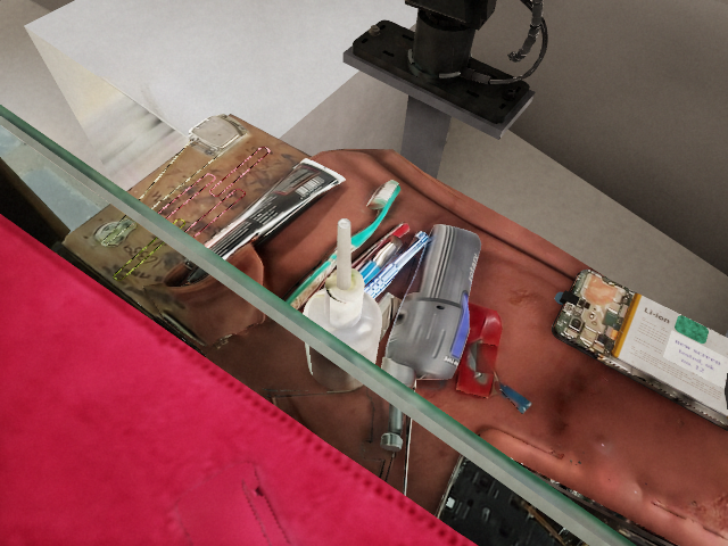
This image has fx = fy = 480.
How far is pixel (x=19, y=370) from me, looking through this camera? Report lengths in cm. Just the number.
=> 13.8
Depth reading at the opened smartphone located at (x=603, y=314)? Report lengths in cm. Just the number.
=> 38.6
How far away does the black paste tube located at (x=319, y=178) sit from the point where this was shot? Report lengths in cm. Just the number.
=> 43.8
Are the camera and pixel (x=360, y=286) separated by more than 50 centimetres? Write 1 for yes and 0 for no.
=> 0
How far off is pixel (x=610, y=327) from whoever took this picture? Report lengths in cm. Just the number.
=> 37.9
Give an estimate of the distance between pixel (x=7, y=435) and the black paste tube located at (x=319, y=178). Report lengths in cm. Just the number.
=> 34.0
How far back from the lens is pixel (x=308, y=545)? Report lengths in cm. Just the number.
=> 11.8
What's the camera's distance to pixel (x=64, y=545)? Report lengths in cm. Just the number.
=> 11.6
